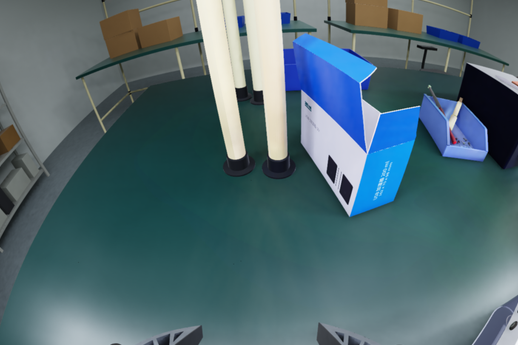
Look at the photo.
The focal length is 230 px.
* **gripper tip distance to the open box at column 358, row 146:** 190 millimetres
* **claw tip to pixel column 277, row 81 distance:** 247 millimetres
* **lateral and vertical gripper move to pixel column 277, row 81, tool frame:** 20 millimetres to the right, 226 millimetres up
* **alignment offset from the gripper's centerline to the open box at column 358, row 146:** 99 millimetres to the right, 144 millimetres up
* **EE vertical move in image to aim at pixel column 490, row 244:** Up
